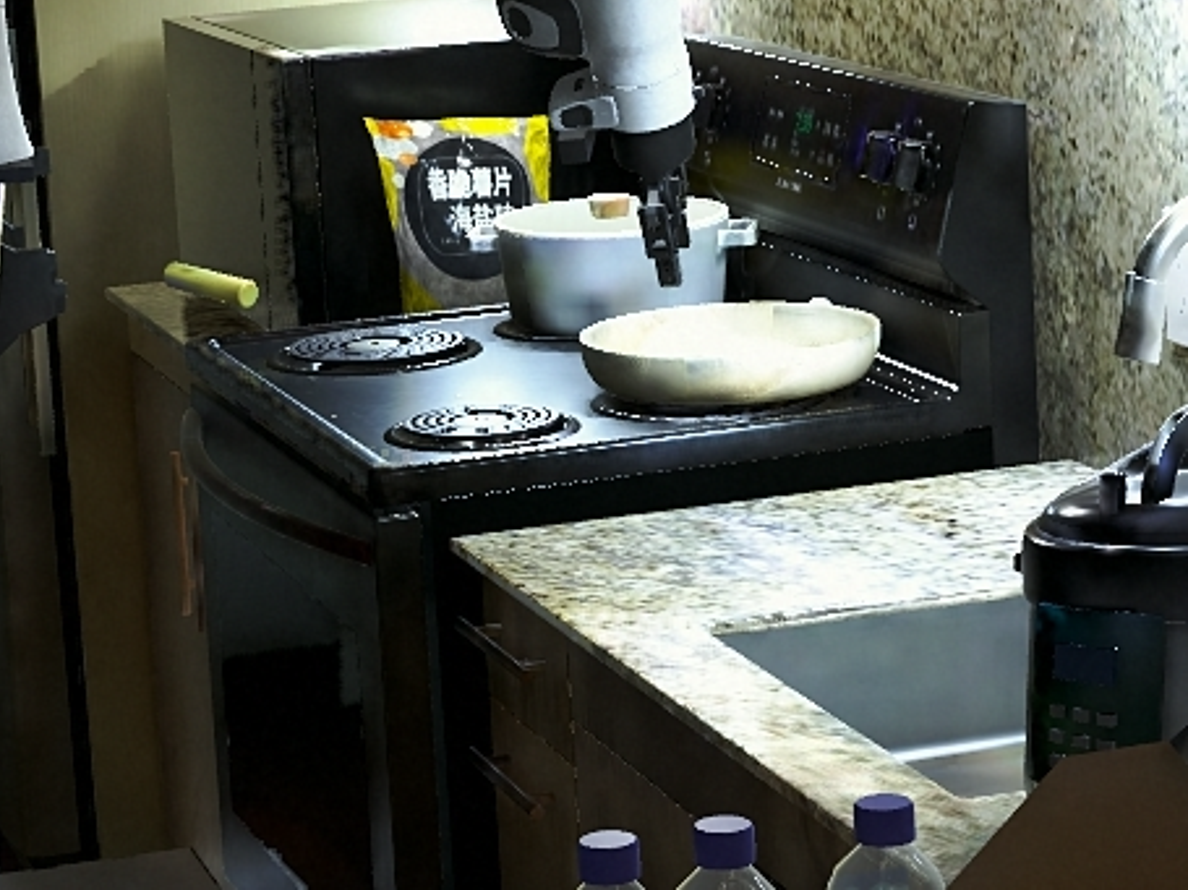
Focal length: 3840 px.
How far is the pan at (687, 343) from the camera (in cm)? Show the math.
Physical size: about 27.9 cm
Opposite edges: (582, 361), (879, 346)
Size in the image = sqrt((879 - 582)^2 + (361 - 346)^2) = 297 px
Distance from the camera = focal length * physical size / size in the image = 3840 * 27.9 / 297 = 360.7 cm
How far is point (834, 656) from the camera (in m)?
3.13
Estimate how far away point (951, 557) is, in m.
3.25
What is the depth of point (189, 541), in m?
4.72
